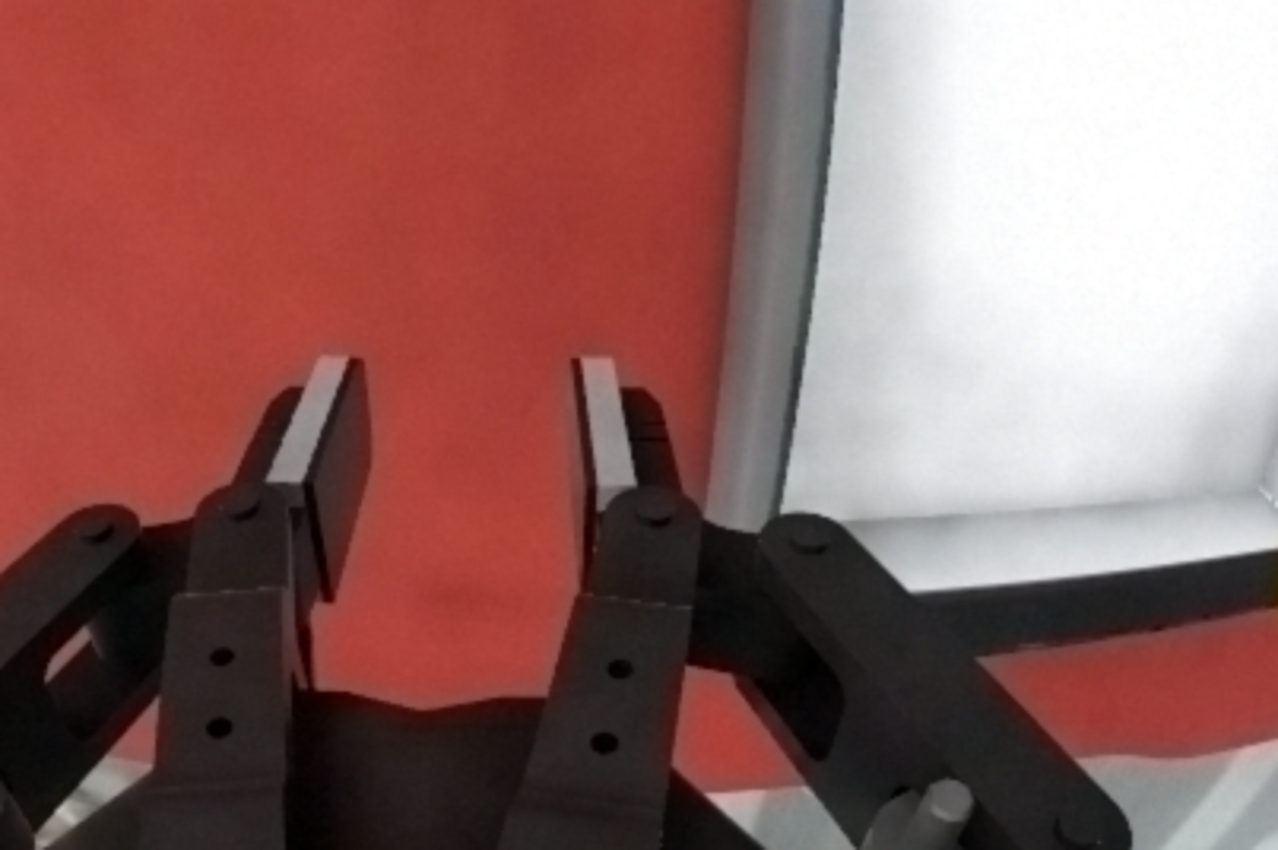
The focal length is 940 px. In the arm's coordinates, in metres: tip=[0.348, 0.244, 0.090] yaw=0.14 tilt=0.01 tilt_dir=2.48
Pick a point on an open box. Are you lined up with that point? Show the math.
Open box: pixel (1146, 128)
Where the gripper would land: (497, 186)
Gap right in the image ≈ 0.202 m
Gap up in the image ≈ 0.027 m
Image right, in the arm's axes = (cos(yaw), sin(yaw)) = (cos(0.14), sin(0.14)) = (0.990, 0.140)
Image up, in the arm's axes = (-sin(yaw), cos(yaw)) = (-0.140, 0.990)
Move = gap right · image right + gap up · image up = 0.202 · (0.990, 0.140) + 0.027 · (-0.140, 0.990) = (0.196, 0.055) m
New position = tip + move = (0.348, 0.244) + (0.196, 0.055) = (0.544, 0.299) m
Length of the move = √(0.196² + 0.055²) = 0.204 m
Lined up (within 0.02 m)? 0.204 ≥ 0.02, so no
